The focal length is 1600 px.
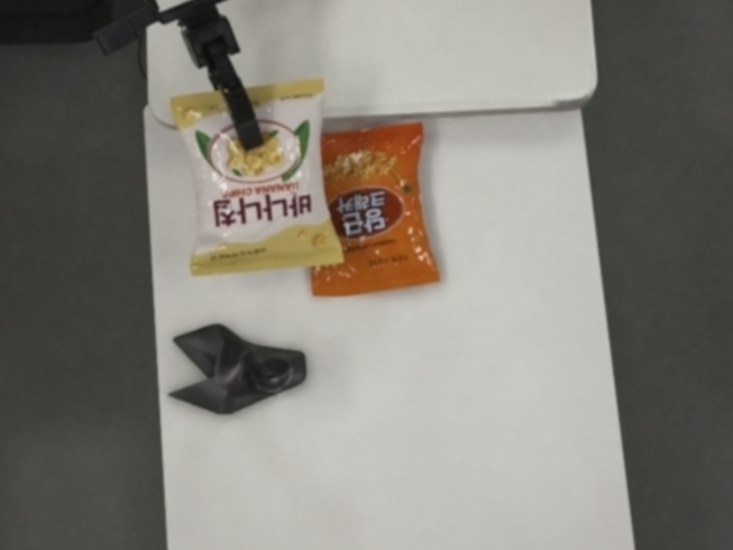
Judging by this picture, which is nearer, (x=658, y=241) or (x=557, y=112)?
(x=557, y=112)

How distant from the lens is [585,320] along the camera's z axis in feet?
6.897

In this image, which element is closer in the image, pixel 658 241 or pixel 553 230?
pixel 553 230

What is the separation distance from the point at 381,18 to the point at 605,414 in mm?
608

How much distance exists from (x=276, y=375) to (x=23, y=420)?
982 mm

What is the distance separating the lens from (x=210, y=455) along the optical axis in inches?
81.16

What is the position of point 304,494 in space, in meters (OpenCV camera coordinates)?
(-0.079, 0.282, 2.050)

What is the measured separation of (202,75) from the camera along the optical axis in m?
2.134

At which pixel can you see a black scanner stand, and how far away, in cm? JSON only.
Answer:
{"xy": [255, 366], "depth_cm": 193.8}

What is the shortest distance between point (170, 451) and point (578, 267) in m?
0.588

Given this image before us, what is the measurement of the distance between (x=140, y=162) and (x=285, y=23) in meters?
0.813

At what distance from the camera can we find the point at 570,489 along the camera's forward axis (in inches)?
80.77

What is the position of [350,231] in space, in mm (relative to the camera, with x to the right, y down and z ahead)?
(-21, -56, 2085)

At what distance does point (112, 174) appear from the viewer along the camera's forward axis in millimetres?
2889

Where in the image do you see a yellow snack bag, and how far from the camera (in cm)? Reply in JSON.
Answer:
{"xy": [282, 205], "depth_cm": 196.3}

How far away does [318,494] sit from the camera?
2.050 metres

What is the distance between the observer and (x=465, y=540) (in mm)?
2037

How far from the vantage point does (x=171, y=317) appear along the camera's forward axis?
2.103 m

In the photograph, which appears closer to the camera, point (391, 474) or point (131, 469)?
point (391, 474)
